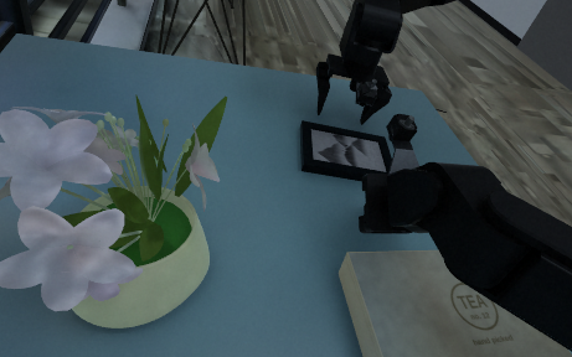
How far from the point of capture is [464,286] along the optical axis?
0.43 m

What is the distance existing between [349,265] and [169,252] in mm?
186

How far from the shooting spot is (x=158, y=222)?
37.1 centimetres

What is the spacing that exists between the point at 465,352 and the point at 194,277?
10.68 inches

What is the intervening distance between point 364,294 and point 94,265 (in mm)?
246

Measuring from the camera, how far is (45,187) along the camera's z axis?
255 millimetres

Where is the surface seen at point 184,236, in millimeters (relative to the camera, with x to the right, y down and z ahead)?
(-93, 53, 372)

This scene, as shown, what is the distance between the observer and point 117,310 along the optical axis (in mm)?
338

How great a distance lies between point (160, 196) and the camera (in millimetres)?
361

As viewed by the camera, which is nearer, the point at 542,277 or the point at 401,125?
the point at 542,277

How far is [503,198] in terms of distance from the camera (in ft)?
0.99

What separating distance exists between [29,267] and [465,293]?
0.40m

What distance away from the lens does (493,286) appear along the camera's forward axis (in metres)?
0.32

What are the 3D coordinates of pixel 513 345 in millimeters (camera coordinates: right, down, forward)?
(233, 170, 386)

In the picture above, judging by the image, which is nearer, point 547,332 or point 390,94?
point 547,332

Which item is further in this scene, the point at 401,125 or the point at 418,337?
the point at 401,125

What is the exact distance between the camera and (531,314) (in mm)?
297

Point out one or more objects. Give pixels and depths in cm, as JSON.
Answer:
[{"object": "flower pot", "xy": [125, 263], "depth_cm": 28.1}]
